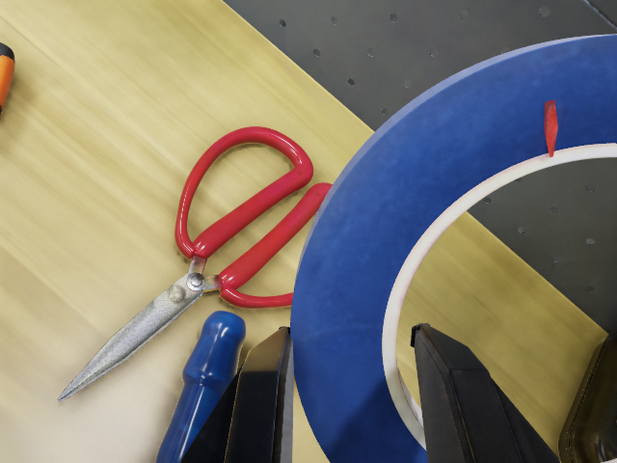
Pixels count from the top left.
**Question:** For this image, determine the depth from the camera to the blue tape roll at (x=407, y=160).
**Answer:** around 10.9 cm

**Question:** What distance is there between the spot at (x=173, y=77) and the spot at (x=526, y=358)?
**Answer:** around 23.7 cm

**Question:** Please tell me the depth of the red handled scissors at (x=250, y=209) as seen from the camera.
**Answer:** around 27.6 cm

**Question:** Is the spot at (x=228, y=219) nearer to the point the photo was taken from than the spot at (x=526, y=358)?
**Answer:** yes

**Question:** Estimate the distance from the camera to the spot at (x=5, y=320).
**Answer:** around 23.0 cm

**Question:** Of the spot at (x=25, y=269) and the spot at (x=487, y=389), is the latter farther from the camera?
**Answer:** no

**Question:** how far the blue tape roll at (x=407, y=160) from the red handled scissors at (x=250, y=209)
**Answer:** around 17.4 cm

